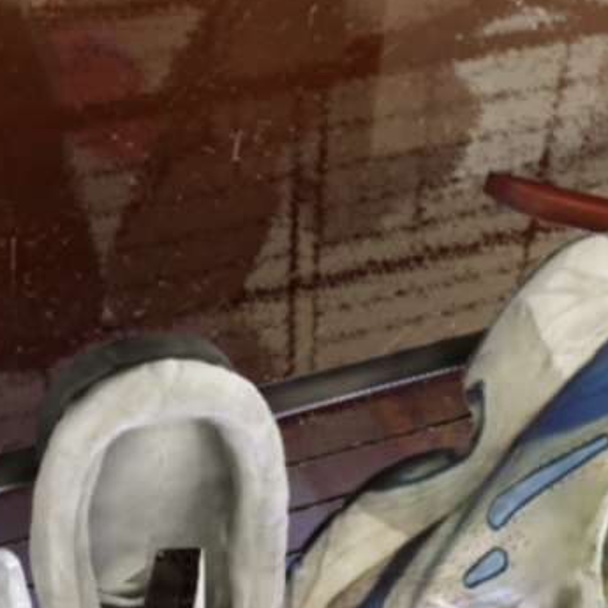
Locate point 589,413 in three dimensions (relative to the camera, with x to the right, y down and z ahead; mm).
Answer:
(102, 40, 358)

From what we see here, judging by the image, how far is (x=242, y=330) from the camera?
21.62 inches

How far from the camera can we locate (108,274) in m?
0.493

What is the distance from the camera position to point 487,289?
24.01 inches

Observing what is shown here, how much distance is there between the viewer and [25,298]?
48.1 centimetres

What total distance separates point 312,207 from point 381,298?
0.084 meters

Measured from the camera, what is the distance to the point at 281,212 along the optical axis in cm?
51.6

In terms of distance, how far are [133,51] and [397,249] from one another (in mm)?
195

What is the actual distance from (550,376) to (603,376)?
0.020 meters

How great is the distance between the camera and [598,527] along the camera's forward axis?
34.9 centimetres

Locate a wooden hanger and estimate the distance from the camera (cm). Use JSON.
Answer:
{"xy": [547, 210], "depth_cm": 44.7}

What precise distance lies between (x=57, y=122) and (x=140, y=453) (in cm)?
18.2

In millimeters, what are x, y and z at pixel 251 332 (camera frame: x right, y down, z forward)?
(-30, 16, 553)

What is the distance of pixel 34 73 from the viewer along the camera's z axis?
0.423 m

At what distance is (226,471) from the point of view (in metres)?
0.354
